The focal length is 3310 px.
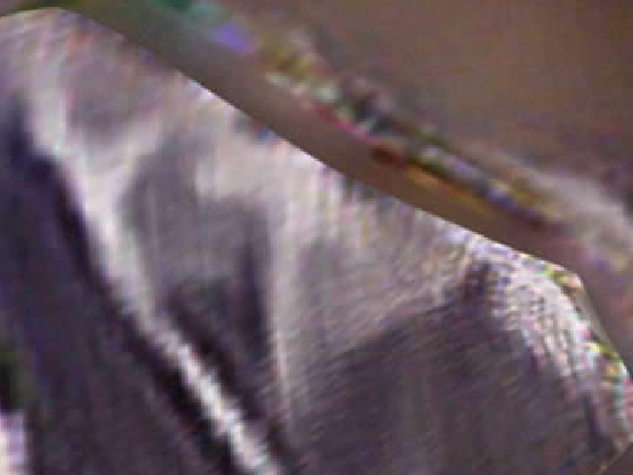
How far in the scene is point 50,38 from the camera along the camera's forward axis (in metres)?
0.485

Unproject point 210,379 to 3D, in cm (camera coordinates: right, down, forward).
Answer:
(-1.4, 1.9, 43.9)

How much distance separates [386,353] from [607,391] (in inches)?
1.19

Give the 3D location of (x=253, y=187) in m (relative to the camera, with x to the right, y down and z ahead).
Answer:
(-0.009, -0.007, 0.469)

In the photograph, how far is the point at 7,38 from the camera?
48.2 centimetres

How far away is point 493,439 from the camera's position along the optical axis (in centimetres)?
43.0

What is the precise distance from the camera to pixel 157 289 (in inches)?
17.70

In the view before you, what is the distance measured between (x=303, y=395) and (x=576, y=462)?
1.46 inches

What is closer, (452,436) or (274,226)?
(452,436)

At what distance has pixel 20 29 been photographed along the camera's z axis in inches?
19.13

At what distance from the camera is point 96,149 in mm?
466

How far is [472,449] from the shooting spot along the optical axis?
42.9 cm

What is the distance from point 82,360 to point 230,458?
0.084ft

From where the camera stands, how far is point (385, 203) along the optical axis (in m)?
0.475

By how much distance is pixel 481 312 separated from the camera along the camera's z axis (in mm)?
444

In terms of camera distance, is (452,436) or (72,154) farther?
(72,154)

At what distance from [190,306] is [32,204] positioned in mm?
27

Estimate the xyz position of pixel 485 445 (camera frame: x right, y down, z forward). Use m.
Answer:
(0.022, 0.027, 0.429)

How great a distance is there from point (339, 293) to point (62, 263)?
0.038 metres

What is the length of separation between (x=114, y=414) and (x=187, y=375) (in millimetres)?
12
